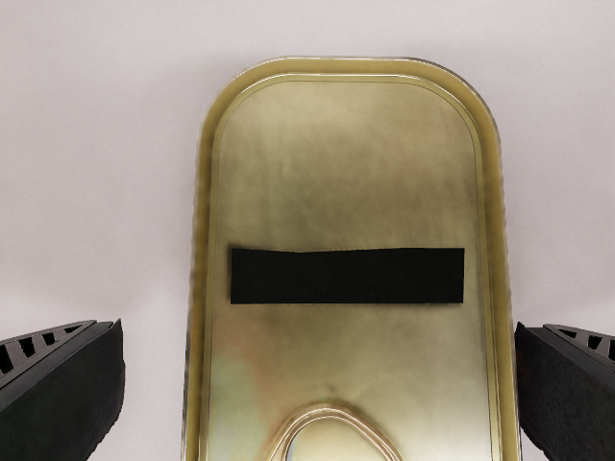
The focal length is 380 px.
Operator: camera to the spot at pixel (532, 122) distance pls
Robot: 124 mm
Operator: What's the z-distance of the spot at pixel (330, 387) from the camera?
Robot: 67 mm
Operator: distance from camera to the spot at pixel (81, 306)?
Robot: 117 mm
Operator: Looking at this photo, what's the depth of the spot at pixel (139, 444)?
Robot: 111 mm
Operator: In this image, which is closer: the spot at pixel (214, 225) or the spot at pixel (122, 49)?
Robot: the spot at pixel (214, 225)
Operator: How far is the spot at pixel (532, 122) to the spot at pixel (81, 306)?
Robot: 154 mm
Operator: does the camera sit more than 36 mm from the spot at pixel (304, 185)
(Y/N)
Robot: Y
